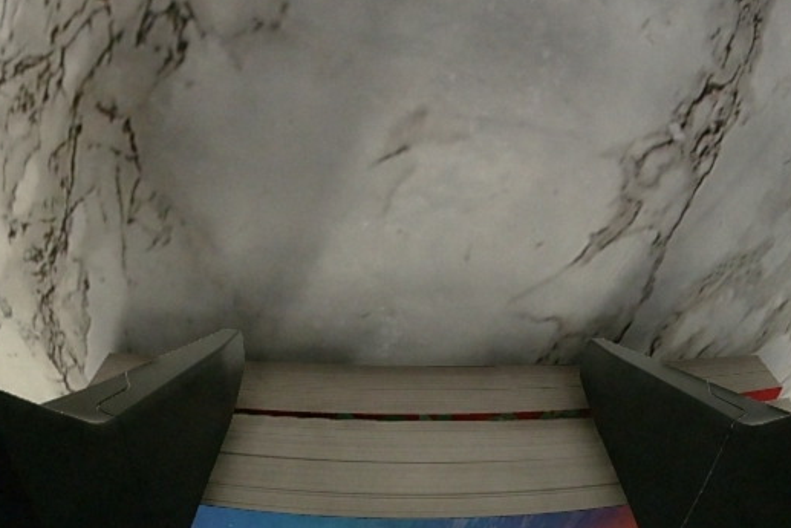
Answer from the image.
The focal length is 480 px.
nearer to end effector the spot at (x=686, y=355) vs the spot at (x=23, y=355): spot at (x=686, y=355)
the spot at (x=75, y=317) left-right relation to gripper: left
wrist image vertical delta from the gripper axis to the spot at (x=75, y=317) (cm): up: 0.5
